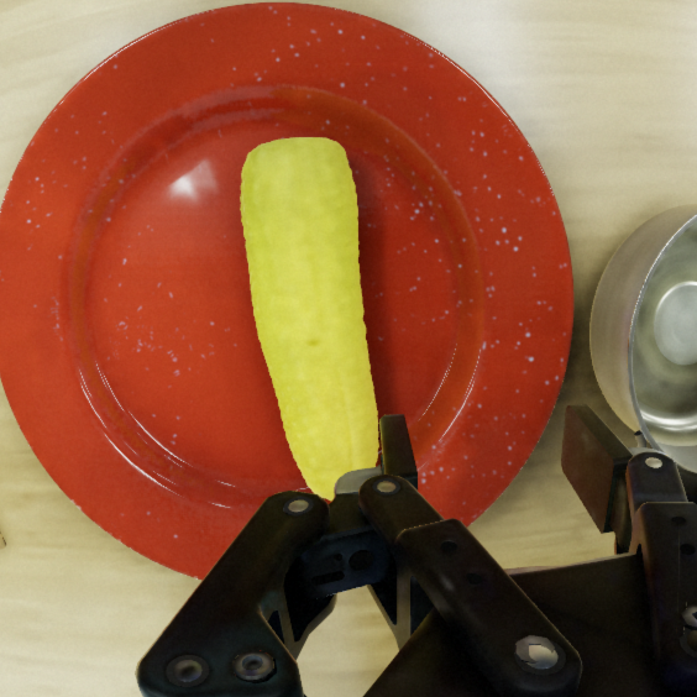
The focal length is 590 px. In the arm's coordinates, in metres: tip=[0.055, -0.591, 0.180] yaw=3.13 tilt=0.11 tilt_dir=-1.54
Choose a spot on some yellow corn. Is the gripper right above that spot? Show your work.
Yellow corn: at (315, 405)
Spot straight below the gripper: (444, 367)
Error right in the image ≈ -0.054 m
Error up in the image ≈ -0.004 m
Image right, in the arm's axes = (cos(yaw), sin(yaw)) = (cos(3.13), sin(3.13)) = (-1.000, 0.012)
Image up, in the arm's axes = (-sin(yaw), cos(yaw)) = (-0.012, -1.000)
Move = error right · image right + error up · image up = -0.054 · (-1.000, 0.012) + (-0.004) · (-0.012, -1.000) = (0.054, 0.003) m
New position = tip + move = (0.055, -0.591) + (0.054, 0.003) = (0.109, -0.588) m
Distance to move = √(0.054² + 0.003²) = 0.054 m
Lined up (within 0.02 m)? 0.054 ≥ 0.02, so no
